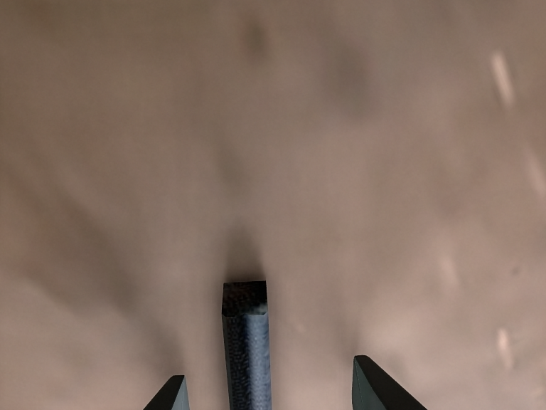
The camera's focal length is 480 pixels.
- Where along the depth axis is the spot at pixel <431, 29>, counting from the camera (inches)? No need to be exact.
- About 3 inches.
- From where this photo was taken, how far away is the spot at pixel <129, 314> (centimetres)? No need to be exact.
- About 11 centimetres.
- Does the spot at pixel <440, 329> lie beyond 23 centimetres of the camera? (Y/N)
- N.
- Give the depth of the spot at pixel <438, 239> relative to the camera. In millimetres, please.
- About 103 millimetres.
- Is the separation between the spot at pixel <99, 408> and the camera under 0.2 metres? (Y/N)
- Y.
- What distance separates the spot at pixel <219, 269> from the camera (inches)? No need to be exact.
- About 4 inches.
